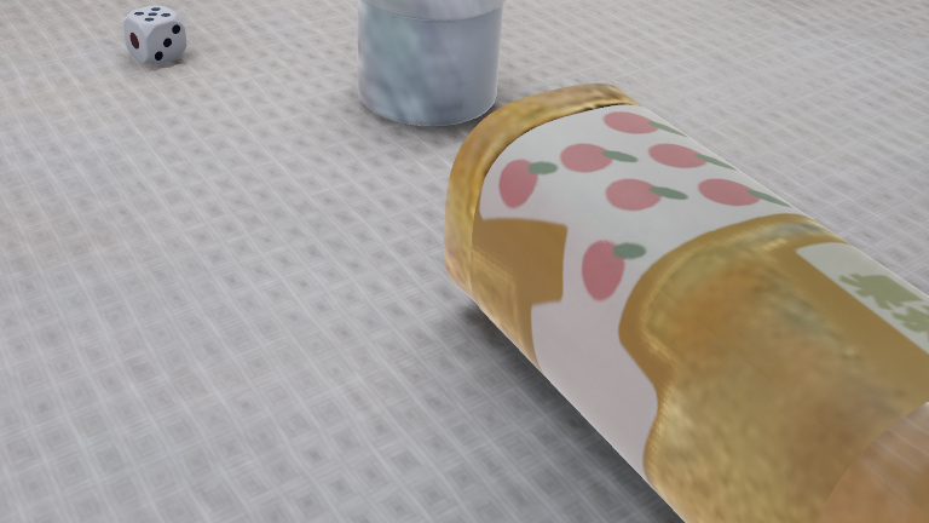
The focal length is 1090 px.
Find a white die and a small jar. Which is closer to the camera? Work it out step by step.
White die: at (148, 44), depth ~ 38.4 cm
Small jar: at (437, 55), depth ~ 34.8 cm
Comparison: 34.8 < 38.4
Closer to the camera: small jar
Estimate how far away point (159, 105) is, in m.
0.37
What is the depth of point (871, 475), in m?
0.17
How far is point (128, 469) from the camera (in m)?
0.23
